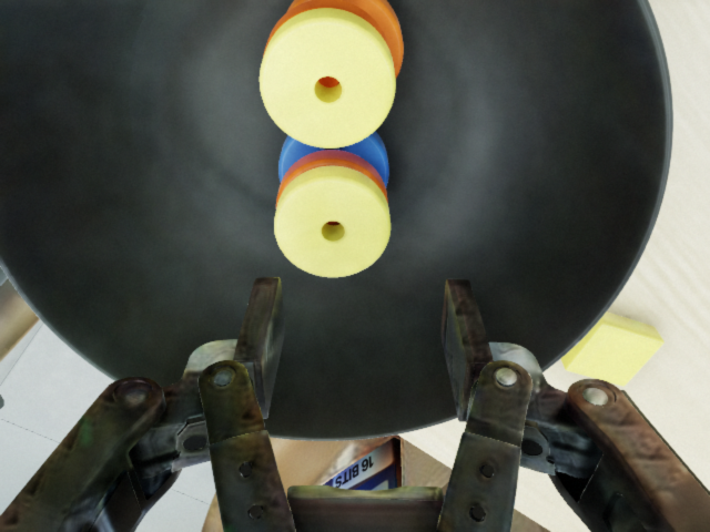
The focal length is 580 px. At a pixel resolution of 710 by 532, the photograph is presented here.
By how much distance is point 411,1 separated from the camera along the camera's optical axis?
0.571 ft

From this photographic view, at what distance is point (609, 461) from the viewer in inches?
4.59

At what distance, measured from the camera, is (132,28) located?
166 mm

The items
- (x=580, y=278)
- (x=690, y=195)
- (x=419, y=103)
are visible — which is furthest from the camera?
(x=690, y=195)

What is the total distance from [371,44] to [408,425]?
119 millimetres

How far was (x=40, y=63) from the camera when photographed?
0.146 m

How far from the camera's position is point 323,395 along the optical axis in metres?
0.205

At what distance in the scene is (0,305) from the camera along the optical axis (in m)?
0.546

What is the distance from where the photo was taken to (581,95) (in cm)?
16.1

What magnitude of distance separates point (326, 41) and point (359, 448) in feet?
2.075

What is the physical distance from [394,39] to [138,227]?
0.104m

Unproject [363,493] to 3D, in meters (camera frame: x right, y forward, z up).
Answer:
(0.002, 0.110, -0.043)

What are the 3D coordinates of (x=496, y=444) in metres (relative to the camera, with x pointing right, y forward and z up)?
(0.027, 0.111, -0.034)

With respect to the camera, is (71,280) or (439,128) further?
(439,128)

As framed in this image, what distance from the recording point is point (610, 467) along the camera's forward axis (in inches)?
4.58

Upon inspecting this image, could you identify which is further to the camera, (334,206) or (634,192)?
(334,206)

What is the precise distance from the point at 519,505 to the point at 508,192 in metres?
0.218

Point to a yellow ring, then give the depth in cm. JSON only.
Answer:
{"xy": [314, 59], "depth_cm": 15.0}
